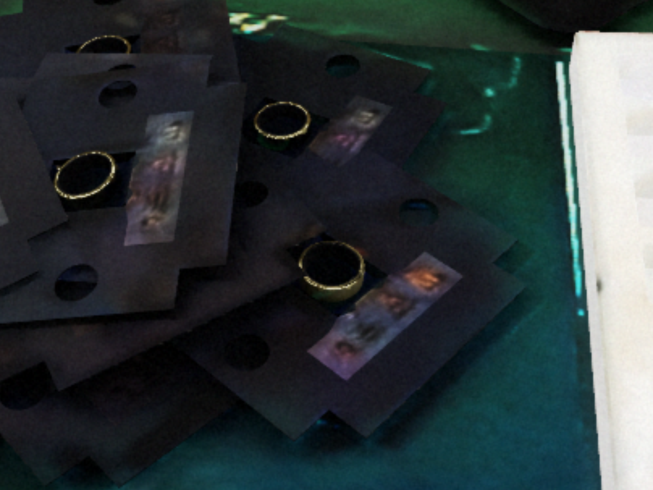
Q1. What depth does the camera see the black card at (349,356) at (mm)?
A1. 347

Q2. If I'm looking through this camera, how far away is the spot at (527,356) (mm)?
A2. 354

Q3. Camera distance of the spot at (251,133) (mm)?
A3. 437

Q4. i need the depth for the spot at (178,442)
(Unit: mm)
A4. 328

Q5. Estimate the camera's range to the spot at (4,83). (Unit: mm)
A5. 431

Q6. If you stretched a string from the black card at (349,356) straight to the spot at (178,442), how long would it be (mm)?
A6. 62

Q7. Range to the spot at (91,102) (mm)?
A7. 403

